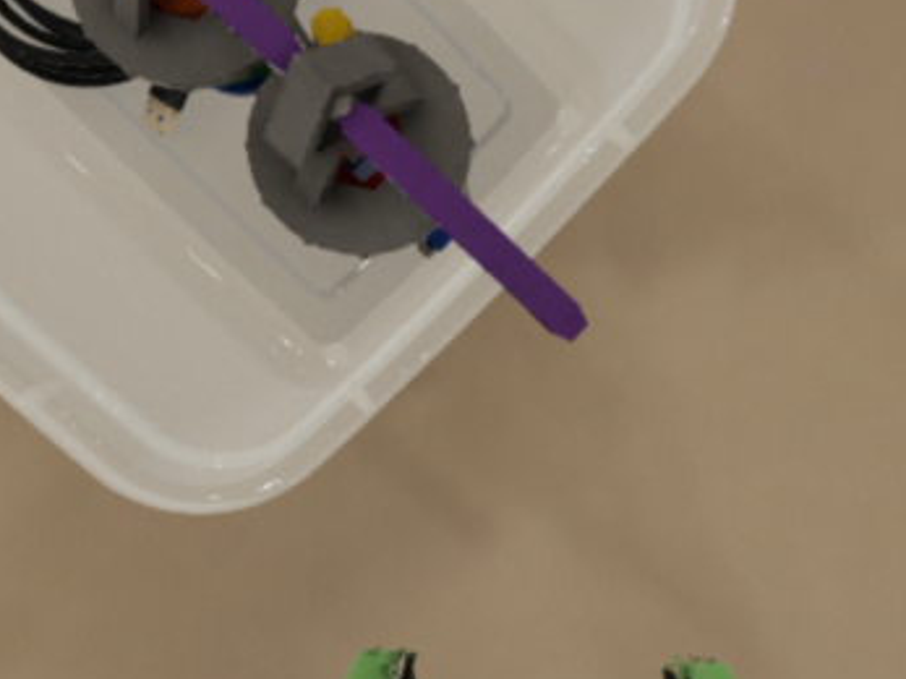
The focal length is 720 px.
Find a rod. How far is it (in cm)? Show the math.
Position in the image: (523, 291)
Endpoints: (336, 101), (579, 332)
Size in the image = √((579 − 336)² + (332 − 101)²) = 335 px
Physical size ≈ 7.6 cm
Depth = focal length × physical size / size in the image = 720 × 7.6 / 335 = 16.3 cm
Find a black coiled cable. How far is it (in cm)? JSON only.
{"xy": [82, 58], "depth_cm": 26.9}
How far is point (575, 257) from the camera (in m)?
0.293
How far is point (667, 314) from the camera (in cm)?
29.4
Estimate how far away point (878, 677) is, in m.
0.301
